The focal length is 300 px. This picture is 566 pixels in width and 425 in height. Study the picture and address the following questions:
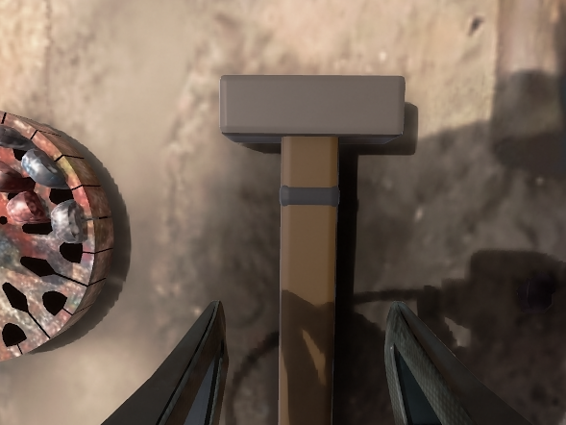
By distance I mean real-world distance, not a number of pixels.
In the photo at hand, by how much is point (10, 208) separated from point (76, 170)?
32 millimetres

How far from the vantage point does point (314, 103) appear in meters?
0.126

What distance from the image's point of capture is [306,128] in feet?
0.417

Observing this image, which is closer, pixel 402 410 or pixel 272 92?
pixel 402 410

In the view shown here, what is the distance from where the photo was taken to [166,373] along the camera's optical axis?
7.1 cm

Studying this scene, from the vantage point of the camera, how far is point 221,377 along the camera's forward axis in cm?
9.5

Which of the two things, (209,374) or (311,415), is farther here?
(311,415)

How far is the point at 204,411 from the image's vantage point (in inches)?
3.48

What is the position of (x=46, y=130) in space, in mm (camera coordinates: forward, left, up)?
(152, 117, 41)

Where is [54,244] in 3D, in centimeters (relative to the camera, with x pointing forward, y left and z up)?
(14.7, 11.0, -1.5)

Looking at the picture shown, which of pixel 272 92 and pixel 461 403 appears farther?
pixel 272 92

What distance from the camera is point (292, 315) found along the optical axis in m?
0.137

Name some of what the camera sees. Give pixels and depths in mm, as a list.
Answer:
- hammer (306, 331): 137 mm

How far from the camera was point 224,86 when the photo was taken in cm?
12.7

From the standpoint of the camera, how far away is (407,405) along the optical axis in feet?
0.289

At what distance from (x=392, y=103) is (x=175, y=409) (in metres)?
0.127

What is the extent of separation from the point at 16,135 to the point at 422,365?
189 mm

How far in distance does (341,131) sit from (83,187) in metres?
0.123
